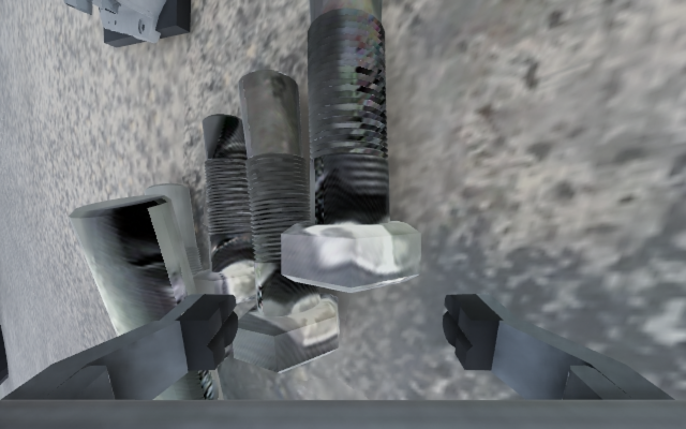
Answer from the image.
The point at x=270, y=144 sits 163 millimeters from the camera.
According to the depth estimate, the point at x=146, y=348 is 62 millimeters from the camera.
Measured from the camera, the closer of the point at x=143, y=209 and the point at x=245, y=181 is the point at x=143, y=209.
